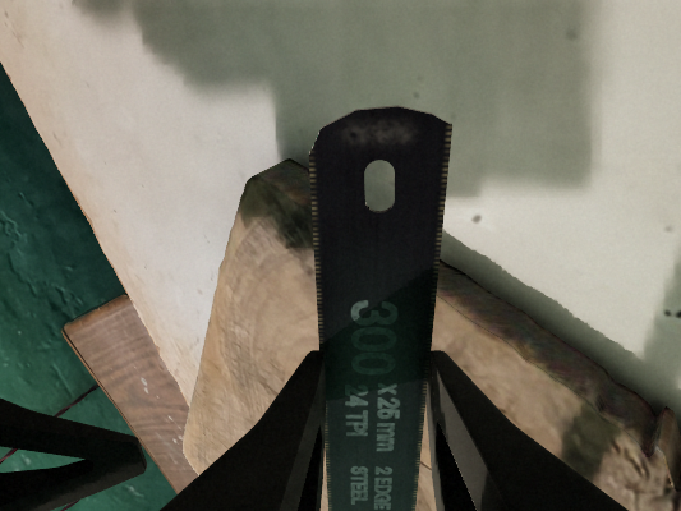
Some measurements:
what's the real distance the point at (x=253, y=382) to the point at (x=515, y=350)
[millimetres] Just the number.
162
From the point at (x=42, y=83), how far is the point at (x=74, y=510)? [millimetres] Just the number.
432
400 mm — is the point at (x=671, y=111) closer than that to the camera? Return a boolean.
True
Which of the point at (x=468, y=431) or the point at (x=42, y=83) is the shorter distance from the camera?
point at (x=468, y=431)
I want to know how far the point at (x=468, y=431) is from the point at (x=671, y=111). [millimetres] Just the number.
131
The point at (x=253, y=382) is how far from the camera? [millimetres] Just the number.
311
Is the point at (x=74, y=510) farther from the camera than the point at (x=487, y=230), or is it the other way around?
point at (x=74, y=510)
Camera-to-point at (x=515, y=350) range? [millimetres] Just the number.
203
